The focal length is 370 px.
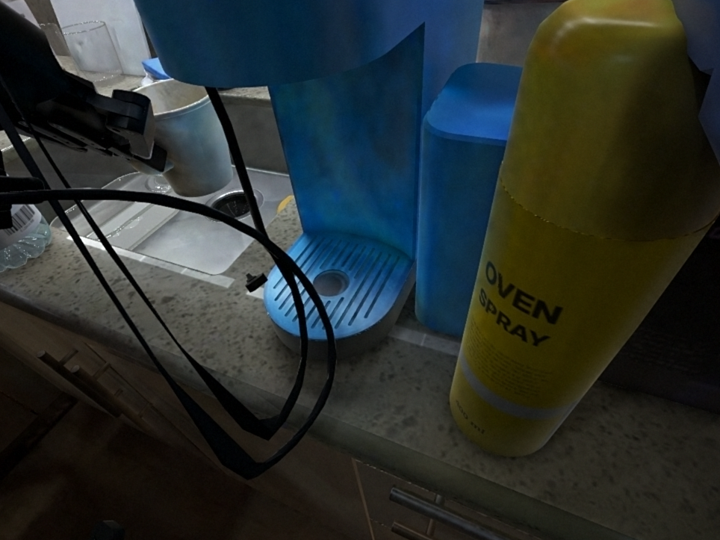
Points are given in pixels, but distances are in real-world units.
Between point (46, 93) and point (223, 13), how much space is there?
173mm

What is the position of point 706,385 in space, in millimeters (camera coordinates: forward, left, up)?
(217, -206, -68)

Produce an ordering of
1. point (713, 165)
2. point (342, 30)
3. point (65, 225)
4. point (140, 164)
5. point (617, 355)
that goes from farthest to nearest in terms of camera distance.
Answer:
1. point (140, 164)
2. point (617, 355)
3. point (65, 225)
4. point (342, 30)
5. point (713, 165)

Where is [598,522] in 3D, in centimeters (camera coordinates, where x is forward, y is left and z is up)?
(19.7, -12.9, -13.7)

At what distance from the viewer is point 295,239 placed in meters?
0.385

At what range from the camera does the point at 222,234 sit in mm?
663

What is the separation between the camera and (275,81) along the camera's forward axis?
5.40 inches

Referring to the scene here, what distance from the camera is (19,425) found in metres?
1.057

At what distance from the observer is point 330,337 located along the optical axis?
0.235m

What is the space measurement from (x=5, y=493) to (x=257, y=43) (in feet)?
4.874

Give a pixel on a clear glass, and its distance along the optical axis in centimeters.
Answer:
(95, 57), 74.5 centimeters

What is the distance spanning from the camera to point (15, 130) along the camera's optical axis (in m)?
0.173

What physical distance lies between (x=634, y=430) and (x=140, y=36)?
0.996m

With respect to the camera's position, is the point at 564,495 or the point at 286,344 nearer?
the point at 564,495

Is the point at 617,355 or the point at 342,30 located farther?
the point at 617,355

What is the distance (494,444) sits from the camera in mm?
214

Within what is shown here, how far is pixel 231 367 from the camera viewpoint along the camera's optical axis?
0.932 ft

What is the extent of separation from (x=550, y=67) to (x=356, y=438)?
0.225m
